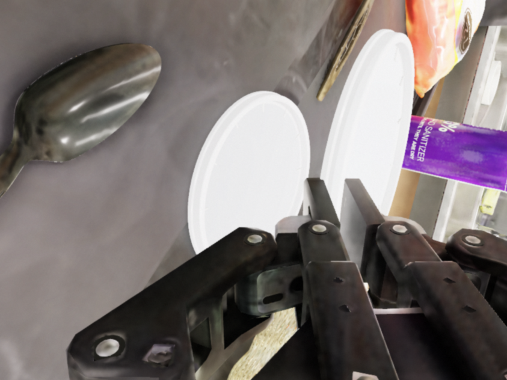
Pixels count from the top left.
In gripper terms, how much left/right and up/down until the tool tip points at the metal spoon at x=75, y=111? 0.096 m left, then 0.032 m up
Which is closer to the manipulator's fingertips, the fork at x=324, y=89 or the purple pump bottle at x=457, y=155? the fork
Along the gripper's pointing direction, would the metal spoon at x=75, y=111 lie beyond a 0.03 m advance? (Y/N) N
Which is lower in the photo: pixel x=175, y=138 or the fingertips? the fingertips
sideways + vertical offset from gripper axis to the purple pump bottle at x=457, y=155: 0.126 m right, then 0.040 m down
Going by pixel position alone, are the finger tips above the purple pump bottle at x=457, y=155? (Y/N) N
